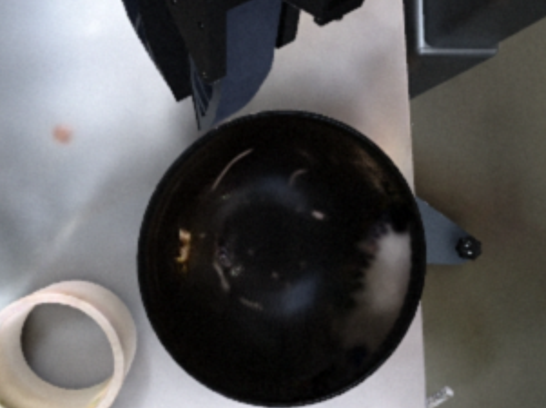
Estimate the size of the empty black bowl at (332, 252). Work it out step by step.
Physical size ≈ 18.0 cm
Opposite edges: (281, 109), (281, 407)
Size in pixels = 407 - 109 = 298 px
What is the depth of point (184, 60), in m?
0.196
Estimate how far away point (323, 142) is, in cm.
25.3
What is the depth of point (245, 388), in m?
0.237
